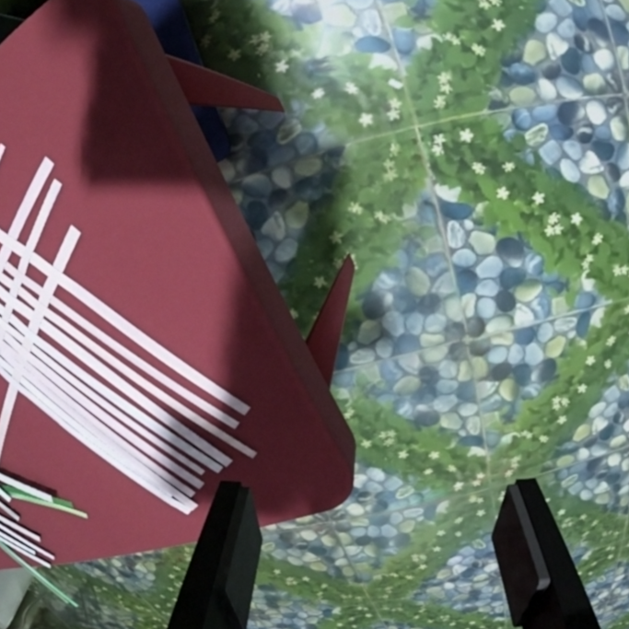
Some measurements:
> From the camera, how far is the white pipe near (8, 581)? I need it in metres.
1.091 metres
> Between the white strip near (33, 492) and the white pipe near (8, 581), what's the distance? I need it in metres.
1.321 metres
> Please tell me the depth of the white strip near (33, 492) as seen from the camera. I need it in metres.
0.354 metres
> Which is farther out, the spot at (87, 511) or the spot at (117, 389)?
the spot at (87, 511)
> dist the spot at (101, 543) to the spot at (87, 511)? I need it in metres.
0.050 metres
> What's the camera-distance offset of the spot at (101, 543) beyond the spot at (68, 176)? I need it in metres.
0.133 metres
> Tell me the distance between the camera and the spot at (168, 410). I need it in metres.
0.311 metres
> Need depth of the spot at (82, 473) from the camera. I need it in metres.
0.350 metres
